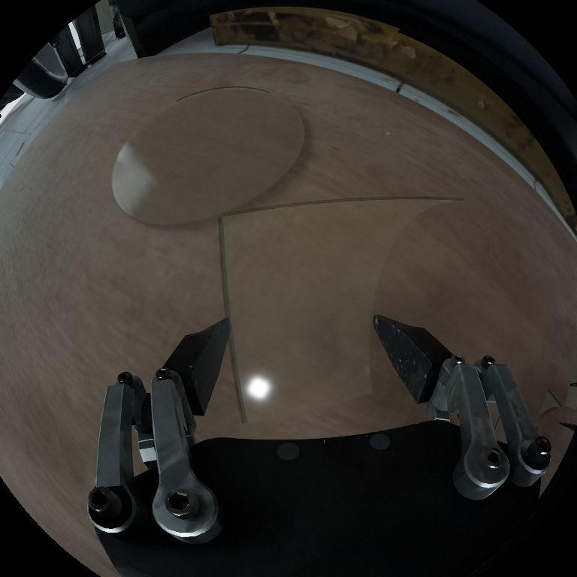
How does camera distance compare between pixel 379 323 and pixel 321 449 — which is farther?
pixel 379 323

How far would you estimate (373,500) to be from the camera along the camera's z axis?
0.03 meters

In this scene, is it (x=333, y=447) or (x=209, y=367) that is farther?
(x=209, y=367)

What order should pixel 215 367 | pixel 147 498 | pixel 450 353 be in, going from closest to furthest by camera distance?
pixel 147 498
pixel 450 353
pixel 215 367

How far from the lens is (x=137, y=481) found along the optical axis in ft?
0.09

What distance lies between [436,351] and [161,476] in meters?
0.09

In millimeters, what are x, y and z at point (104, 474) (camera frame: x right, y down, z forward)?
(-32, 32, 23)

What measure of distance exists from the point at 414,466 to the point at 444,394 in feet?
0.13

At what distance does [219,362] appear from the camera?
102 mm

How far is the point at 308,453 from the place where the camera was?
40 millimetres

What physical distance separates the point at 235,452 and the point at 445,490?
0.04 metres

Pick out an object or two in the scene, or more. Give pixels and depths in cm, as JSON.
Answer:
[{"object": "clear glass offcut", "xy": [319, 312], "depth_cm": 12.8}, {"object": "clear glass circle", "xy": [161, 164], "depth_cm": 19.7}]

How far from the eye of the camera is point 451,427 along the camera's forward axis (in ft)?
0.13

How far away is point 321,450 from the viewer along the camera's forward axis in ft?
0.13

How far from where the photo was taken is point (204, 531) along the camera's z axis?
0.02m

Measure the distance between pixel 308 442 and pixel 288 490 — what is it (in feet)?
0.04

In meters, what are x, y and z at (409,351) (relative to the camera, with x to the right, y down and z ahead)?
(0.050, 0.026, 0.086)

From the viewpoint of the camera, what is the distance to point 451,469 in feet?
0.10
